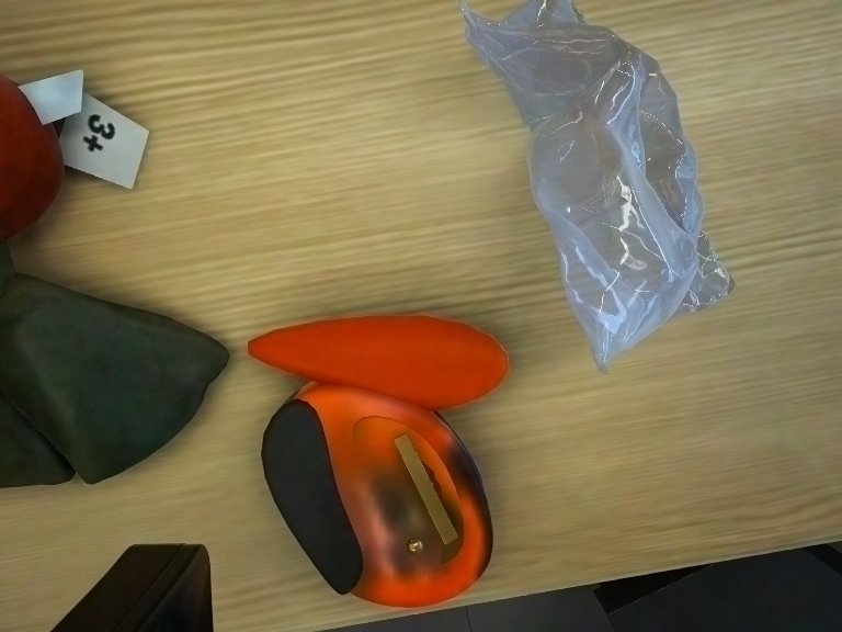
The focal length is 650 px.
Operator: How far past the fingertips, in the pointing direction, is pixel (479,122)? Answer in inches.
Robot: 9.3 inches
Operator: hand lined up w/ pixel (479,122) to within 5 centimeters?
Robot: no
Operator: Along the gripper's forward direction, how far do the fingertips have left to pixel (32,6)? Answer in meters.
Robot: 0.232 meters
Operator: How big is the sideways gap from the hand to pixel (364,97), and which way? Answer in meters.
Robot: left 0.042 meters
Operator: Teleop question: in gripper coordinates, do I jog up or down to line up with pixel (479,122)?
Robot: up
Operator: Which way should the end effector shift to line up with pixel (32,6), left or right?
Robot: left
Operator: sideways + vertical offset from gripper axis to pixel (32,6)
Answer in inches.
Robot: left 7.4 inches, up 5.3 inches
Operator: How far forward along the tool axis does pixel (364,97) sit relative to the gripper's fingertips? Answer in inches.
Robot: 9.2 inches
